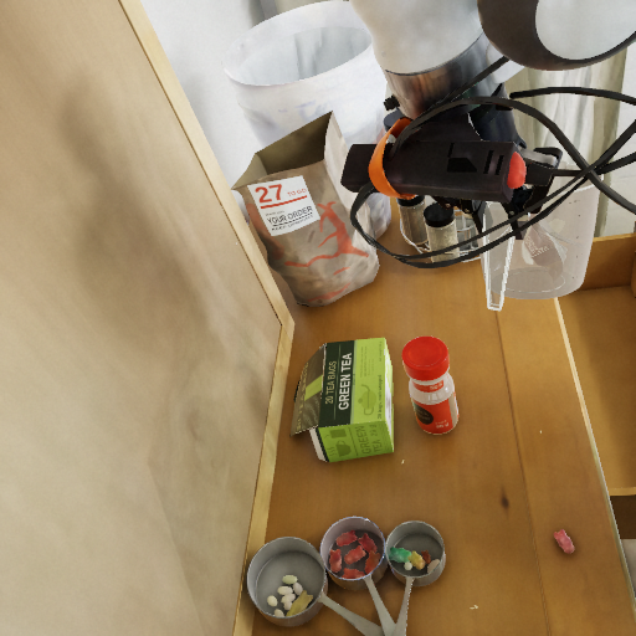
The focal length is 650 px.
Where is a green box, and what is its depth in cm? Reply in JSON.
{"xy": [365, 411], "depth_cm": 78.0}
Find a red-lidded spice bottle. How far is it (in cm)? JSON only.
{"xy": [429, 413], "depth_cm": 78.1}
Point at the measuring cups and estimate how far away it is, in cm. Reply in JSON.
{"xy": [281, 564], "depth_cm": 73.2}
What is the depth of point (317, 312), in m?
1.017
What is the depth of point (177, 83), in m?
0.728
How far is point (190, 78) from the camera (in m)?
1.108
